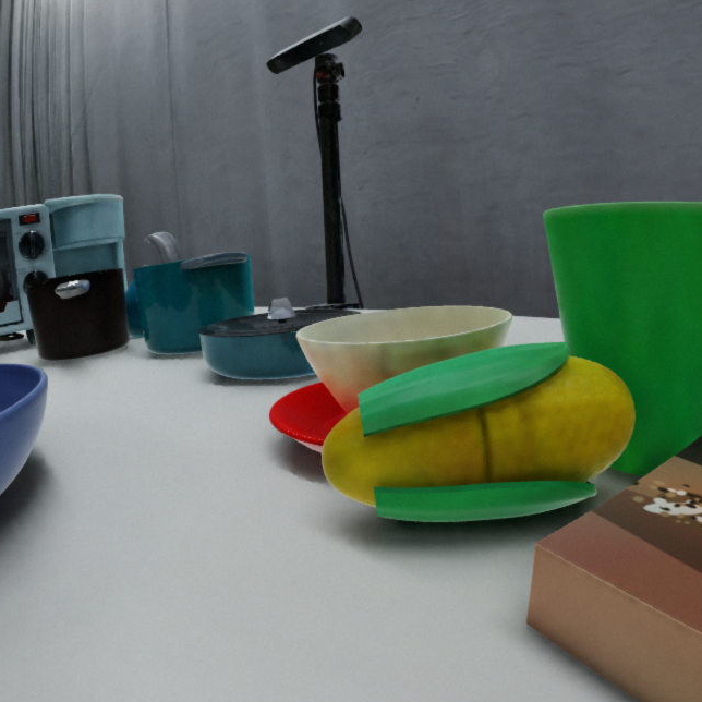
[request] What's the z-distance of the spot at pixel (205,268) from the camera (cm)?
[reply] It's about 41.1 centimetres away.
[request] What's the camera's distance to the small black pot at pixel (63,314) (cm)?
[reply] 44.7 centimetres from the camera.
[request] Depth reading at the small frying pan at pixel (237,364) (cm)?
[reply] 29.8 centimetres, roughly.
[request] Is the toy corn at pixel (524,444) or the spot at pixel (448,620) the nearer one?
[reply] The spot at pixel (448,620) is closer to the camera.
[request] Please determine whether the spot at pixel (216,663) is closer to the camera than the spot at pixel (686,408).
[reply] yes
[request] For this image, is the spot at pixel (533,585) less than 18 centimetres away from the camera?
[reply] yes
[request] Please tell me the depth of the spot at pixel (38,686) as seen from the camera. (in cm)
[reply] It's 6.7 centimetres away.
